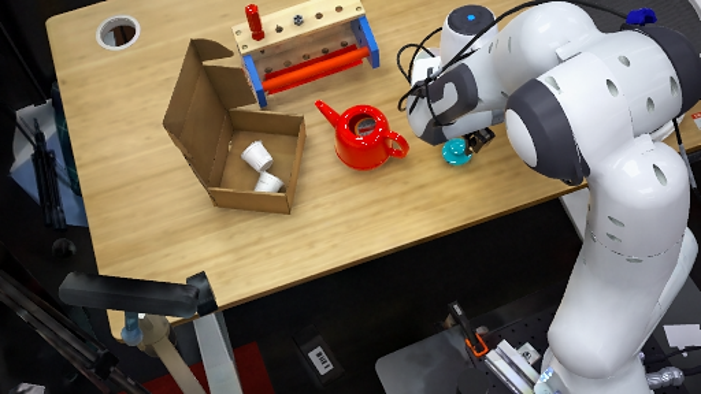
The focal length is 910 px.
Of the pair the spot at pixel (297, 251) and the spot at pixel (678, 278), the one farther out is the spot at pixel (297, 251).
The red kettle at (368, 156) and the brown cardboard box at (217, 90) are 0.30 meters apart.
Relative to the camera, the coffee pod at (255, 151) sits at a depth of 1.69 meters.
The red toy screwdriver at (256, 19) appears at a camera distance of 1.66 meters.
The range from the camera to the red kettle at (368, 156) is 1.66 meters.
